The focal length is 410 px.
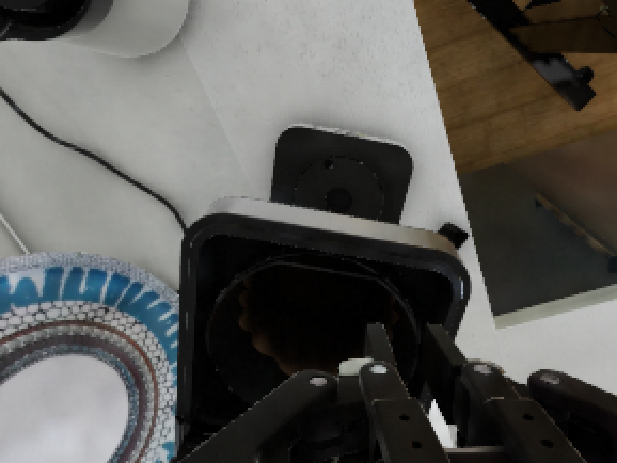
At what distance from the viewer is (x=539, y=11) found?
0.963m

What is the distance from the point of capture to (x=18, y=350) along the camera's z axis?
52.1cm

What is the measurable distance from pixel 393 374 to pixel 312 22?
471 millimetres

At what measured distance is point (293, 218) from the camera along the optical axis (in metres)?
0.238

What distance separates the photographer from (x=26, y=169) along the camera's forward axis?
0.616 m

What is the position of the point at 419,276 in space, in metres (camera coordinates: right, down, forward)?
(0.079, 0.030, 0.261)

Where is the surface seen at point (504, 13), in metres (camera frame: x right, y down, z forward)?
(0.591, -0.624, 1.125)

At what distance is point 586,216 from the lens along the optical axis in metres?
0.836

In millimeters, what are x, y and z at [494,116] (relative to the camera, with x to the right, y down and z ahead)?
(665, -390, 1338)

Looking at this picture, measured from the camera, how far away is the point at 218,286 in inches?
11.10

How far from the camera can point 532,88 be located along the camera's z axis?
1286mm

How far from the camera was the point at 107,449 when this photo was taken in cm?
58.0

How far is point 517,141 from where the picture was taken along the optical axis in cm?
135.9

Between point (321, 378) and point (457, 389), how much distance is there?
1.76 inches
